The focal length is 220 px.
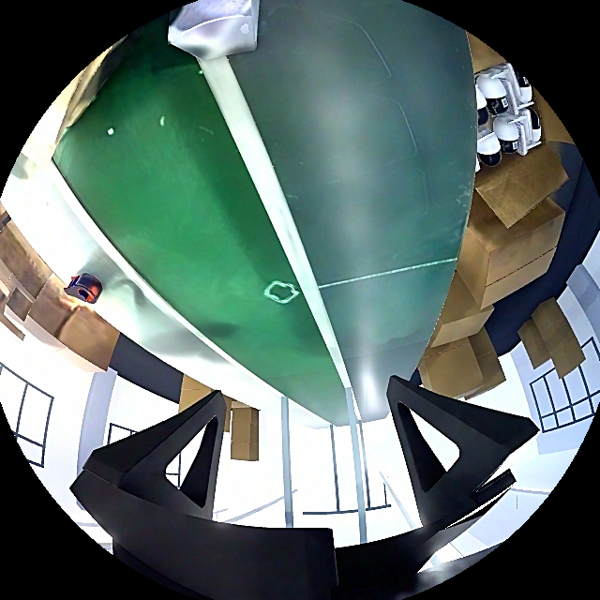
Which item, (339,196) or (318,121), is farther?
(339,196)

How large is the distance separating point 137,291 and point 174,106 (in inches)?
20.14

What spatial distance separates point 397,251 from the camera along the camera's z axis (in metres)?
0.47

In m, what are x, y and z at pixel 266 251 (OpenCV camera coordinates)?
(-0.072, -0.105, 0.462)

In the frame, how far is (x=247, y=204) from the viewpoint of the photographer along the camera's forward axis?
373mm

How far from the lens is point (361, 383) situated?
1.25 meters

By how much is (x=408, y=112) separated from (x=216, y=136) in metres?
0.32

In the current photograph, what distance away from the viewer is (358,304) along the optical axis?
0.62 meters

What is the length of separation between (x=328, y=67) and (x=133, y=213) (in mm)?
454

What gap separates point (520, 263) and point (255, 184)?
4.068 feet

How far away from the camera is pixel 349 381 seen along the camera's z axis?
1.18 meters

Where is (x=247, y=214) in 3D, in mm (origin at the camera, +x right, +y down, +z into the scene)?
(-100, -164, 388)

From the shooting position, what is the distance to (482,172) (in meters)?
0.56

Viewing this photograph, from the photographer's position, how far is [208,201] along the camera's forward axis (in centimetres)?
35.7

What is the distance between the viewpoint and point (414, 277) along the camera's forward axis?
543mm

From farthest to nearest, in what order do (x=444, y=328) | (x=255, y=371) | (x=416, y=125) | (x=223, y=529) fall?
(x=444, y=328), (x=255, y=371), (x=416, y=125), (x=223, y=529)

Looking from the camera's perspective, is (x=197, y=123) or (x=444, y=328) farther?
(x=444, y=328)
